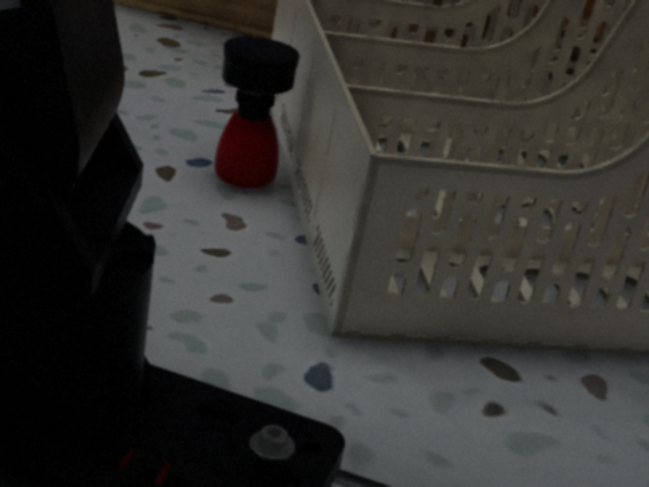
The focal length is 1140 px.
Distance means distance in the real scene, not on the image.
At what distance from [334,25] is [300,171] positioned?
117mm

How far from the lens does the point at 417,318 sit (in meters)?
0.51

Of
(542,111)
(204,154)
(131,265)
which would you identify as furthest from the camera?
(204,154)

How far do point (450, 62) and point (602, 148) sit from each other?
102 mm

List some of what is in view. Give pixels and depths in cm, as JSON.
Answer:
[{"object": "red handled stamp", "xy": [252, 158], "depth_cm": 61.6}]

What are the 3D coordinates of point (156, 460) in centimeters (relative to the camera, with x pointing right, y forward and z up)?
(-5.4, 36.9, -7.0)

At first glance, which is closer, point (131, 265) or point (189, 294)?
point (131, 265)

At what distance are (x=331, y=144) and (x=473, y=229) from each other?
91 millimetres

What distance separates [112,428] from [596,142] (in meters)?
0.39

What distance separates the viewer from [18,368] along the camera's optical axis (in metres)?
0.35

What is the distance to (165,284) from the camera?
0.52 m

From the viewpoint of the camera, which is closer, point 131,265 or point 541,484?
point 131,265

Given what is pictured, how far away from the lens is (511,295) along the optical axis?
50.8cm

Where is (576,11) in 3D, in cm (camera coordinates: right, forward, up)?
(13.8, 61.9, 12.6)

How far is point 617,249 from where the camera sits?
0.60 metres

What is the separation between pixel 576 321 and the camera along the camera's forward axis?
0.52 metres

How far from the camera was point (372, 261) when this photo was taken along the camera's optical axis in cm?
49.0

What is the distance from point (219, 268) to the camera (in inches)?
21.48
